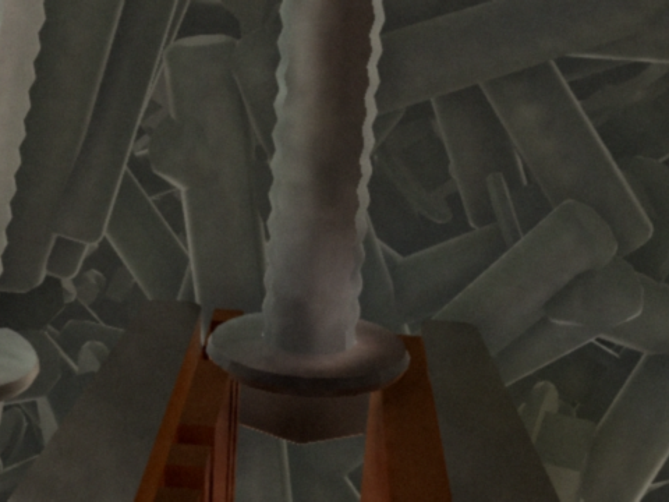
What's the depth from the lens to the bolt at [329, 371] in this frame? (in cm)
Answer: I'd estimate 5.8 cm.
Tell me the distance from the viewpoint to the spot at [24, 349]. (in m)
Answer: The spot at [24, 349] sits about 0.067 m away.
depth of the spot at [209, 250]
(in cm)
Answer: 6.8 cm from the camera.
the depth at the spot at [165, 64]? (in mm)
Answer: About 64 mm.
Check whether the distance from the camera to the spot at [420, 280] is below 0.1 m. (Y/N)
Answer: Y.
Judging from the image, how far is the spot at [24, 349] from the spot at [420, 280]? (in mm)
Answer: They're about 30 mm apart.
